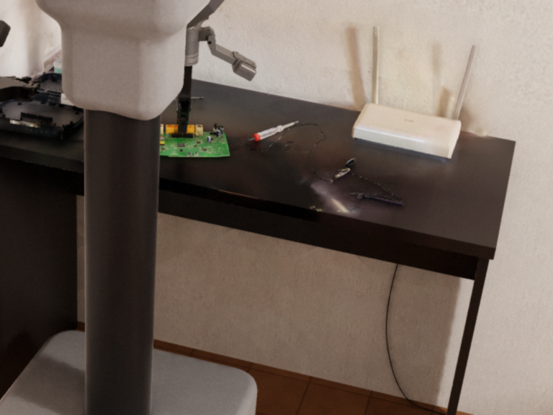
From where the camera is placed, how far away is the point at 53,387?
226.7cm

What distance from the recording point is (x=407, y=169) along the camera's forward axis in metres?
2.165

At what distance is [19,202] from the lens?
235.4 centimetres

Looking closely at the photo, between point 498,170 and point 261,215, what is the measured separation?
579 mm

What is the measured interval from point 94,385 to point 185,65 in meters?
0.634

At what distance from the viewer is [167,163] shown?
2.102m

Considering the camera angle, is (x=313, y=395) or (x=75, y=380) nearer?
(x=75, y=380)

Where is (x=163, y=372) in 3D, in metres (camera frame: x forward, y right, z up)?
(2.335, -0.237, -0.348)

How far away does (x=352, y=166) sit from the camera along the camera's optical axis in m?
2.156

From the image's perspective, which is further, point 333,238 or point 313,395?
point 313,395

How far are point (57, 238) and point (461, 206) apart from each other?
102.1 cm

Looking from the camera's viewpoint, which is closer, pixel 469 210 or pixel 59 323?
pixel 469 210

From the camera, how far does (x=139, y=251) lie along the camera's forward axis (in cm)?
196.9

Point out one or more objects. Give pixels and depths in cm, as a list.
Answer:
- white router (390, 124): 225.1 cm
- green circuit board (189, 147): 216.0 cm

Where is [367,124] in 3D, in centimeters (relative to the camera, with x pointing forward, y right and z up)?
(224.1, 18.5, 16.9)

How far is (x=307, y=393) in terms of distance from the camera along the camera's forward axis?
8.899 ft

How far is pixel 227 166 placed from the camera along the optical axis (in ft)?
6.930

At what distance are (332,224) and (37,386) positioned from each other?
2.384 ft
